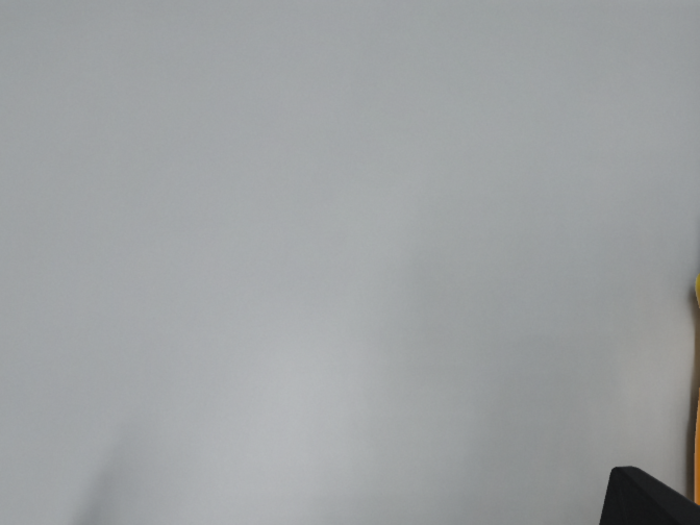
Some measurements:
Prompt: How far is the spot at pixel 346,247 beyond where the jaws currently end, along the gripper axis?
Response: 7.9 cm

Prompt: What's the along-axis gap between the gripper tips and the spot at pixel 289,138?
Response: 9.8 cm

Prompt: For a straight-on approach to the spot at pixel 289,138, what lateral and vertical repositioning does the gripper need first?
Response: 0.1 cm right / 1.5 cm up

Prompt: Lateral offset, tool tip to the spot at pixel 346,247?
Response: 1.2 cm right

